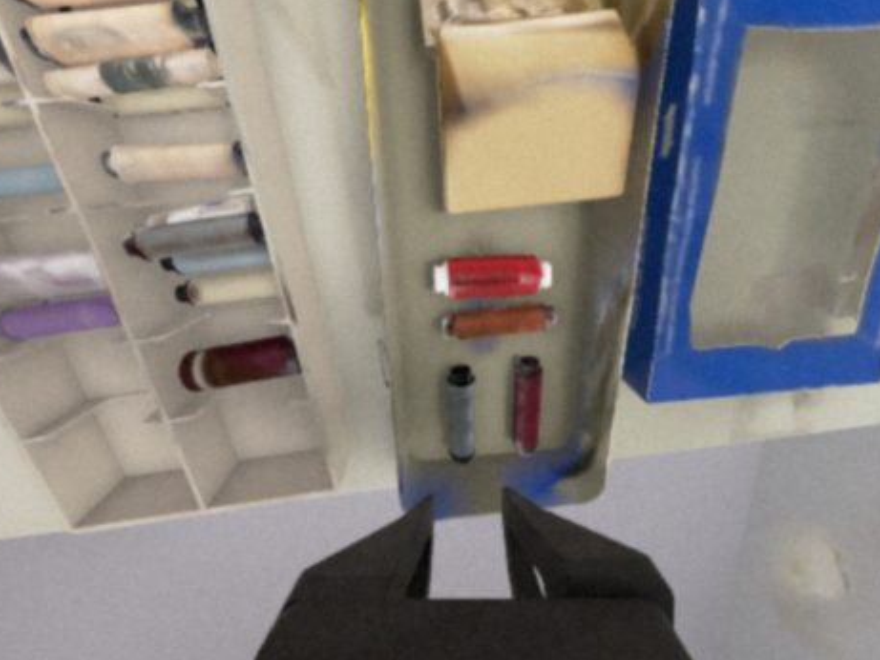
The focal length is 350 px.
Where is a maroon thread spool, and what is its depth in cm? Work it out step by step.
Position in the image: (523, 388)
Opposite edges: (524, 455), (528, 354)
Span in pixels = √((528 − 524)² + (455 − 354)²) = 101 px
Actual span ≈ 6.1 cm
Distance = focal length × actual span ÷ span in pixels = 350 × 6.1 ÷ 101 = 21.1 cm
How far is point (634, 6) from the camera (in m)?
0.145
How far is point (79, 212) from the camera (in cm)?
13.5
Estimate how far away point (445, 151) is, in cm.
14.8
